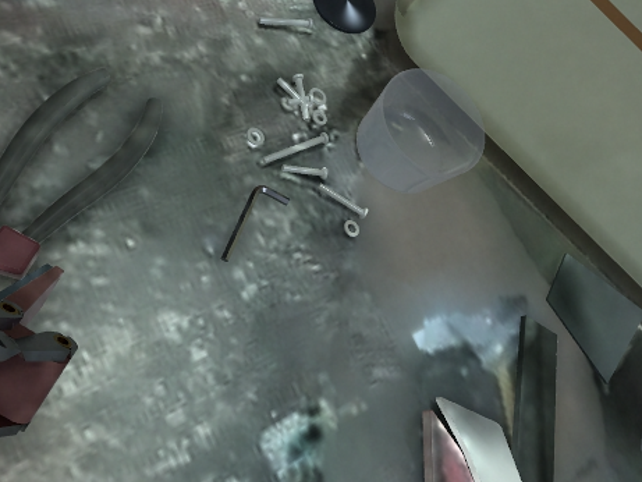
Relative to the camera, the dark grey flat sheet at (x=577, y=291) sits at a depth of 0.395m.
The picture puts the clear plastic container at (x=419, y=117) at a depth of 0.381m.
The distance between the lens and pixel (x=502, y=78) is 0.351m.
